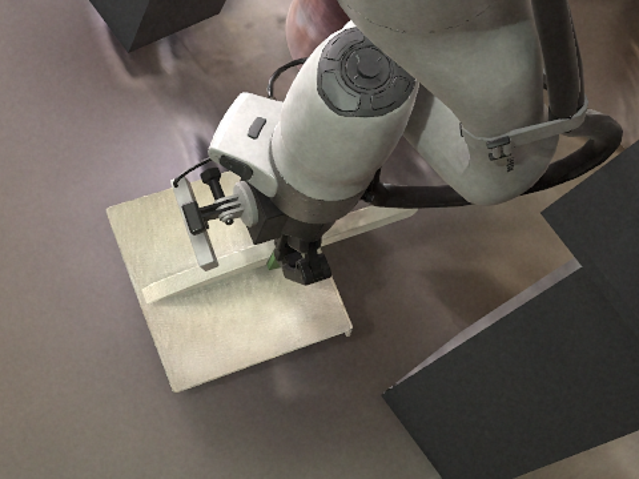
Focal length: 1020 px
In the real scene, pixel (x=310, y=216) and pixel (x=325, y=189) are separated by 4.7 cm, point to point.
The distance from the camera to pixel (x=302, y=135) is 73.3 cm.
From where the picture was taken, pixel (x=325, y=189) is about 78.8 cm away.
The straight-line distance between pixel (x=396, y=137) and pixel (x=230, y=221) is 18.6 cm.
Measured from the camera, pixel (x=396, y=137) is 73.4 cm away.
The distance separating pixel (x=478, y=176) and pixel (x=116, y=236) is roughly 41.5 cm.
